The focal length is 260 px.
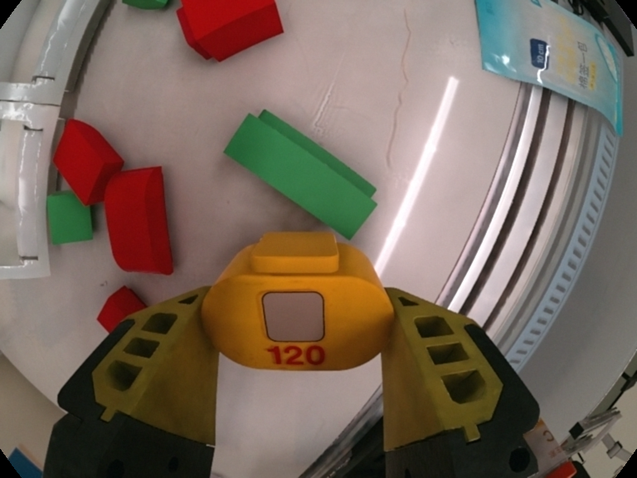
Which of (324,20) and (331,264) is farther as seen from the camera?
(324,20)

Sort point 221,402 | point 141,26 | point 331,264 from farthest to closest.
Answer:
point 221,402 > point 141,26 > point 331,264

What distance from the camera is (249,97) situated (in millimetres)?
120

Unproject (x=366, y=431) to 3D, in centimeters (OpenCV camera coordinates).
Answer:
(4.3, 17.6, 19.2)

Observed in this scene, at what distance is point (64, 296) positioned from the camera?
15.8 cm

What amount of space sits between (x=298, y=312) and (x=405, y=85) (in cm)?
12.3

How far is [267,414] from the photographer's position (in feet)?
0.611

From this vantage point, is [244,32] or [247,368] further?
[247,368]

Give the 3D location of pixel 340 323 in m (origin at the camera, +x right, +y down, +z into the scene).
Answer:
(0.007, 0.026, 0.079)

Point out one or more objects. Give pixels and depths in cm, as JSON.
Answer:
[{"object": "small green toy brick", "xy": [72, 221], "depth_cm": 11.6}, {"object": "rounded orange toy", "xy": [272, 284], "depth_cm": 7.4}, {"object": "long red toy brick", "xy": [135, 225], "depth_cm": 11.5}]

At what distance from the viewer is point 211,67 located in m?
0.114

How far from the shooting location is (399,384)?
67 mm

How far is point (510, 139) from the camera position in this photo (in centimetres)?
12.8

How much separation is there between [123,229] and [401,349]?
14.3cm

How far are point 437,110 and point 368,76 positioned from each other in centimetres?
4.2

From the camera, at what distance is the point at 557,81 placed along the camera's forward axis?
0.100m

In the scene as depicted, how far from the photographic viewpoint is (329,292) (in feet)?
0.247

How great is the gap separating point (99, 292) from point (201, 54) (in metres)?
0.185
